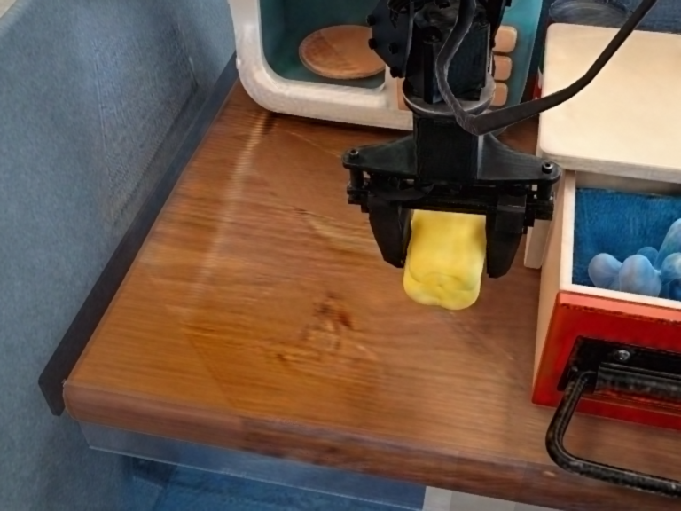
(1) the camera and point (322, 141) less than 40 cm apart? (Y/N)
Solution: N.
(2) Tell me how far into the scene point (360, 218) sits, measured from the camera.
Solution: Roughly 55.7 cm from the viewpoint.
(3) Looking at this photo, would you say point (191, 11) is nearer to the camera than point (559, 446)? (Y/N)
Solution: N.
